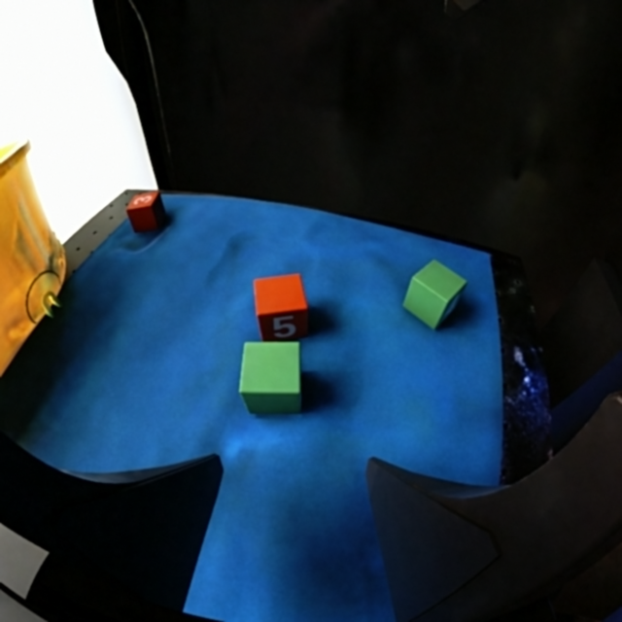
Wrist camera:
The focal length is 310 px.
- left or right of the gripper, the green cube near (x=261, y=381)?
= left
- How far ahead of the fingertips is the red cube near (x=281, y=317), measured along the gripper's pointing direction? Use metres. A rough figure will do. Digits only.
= 0.08
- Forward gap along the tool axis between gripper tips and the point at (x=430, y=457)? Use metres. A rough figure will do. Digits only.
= 0.02
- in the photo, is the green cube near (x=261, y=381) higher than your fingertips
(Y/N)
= Y
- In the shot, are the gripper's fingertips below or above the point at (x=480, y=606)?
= above
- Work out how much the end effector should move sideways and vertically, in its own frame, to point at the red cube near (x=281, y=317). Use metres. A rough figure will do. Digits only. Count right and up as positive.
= -0.01, 0.03
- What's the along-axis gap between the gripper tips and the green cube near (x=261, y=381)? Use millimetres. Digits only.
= 39
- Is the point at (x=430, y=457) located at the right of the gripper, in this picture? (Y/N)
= Y
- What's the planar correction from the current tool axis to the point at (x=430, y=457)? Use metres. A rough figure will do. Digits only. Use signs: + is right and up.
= 0.07, -0.03
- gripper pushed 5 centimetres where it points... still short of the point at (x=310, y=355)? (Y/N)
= Y
